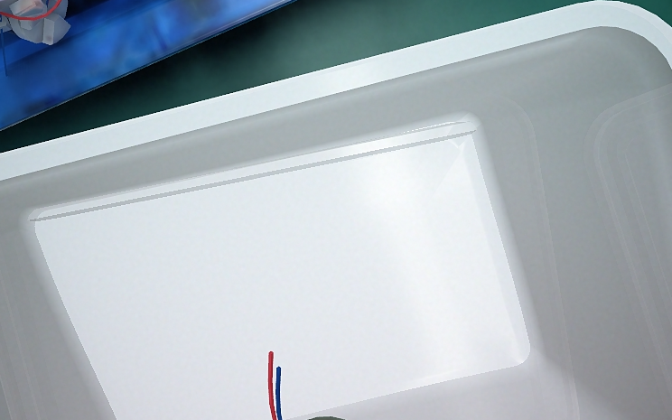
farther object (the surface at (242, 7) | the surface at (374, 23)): the surface at (374, 23)
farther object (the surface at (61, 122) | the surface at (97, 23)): the surface at (61, 122)
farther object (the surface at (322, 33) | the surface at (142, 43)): the surface at (322, 33)
